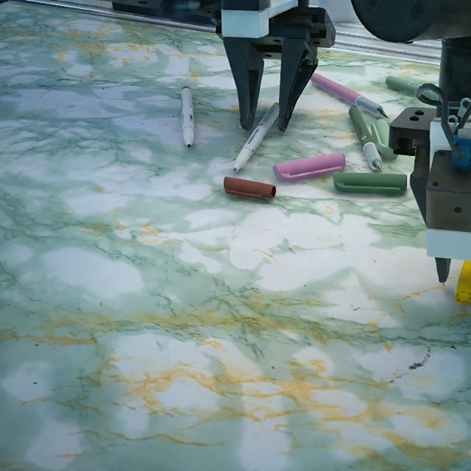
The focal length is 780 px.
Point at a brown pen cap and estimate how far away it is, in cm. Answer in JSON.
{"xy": [249, 186], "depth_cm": 59.7}
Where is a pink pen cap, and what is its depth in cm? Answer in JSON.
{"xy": [333, 162], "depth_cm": 63.0}
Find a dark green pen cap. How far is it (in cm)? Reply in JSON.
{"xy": [366, 183], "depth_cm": 60.1}
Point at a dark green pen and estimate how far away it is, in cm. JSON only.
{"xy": [376, 159], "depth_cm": 63.0}
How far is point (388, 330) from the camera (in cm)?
46.4
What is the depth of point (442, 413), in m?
0.406
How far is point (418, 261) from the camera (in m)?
0.524
